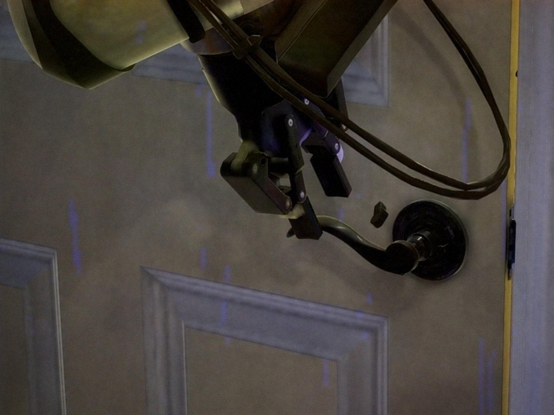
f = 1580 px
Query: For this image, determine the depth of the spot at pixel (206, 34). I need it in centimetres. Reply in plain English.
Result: It's 107 centimeters away.
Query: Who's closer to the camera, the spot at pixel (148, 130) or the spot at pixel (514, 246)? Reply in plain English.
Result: The closer one is the spot at pixel (514, 246).
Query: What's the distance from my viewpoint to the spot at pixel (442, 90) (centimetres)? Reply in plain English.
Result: Its depth is about 119 centimeters.
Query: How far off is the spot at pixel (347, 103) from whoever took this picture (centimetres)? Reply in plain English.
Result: Estimated at 124 centimeters.
